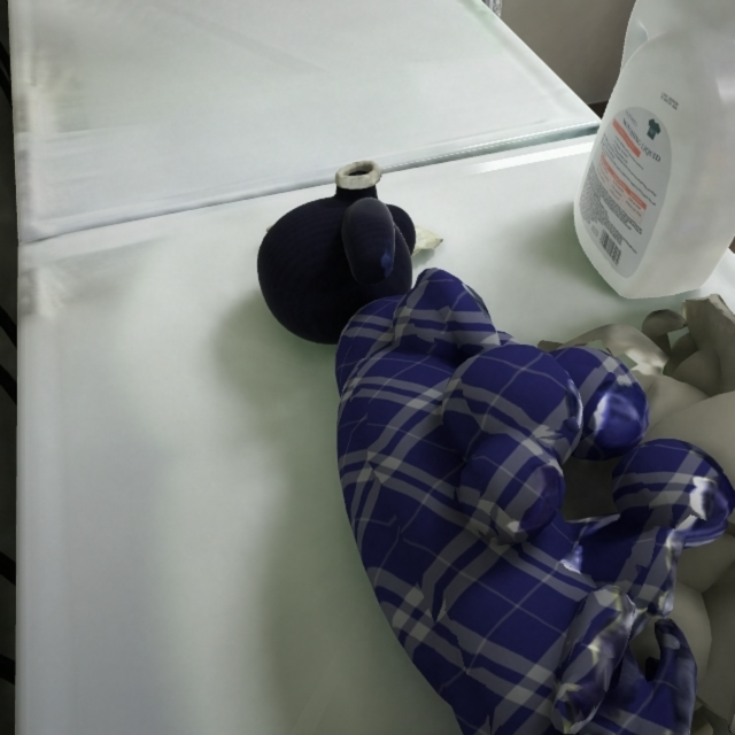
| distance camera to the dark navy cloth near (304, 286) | 21.8 inches. |
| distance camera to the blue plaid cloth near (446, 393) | 15.8 inches. |
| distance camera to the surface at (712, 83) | 19.9 inches. |
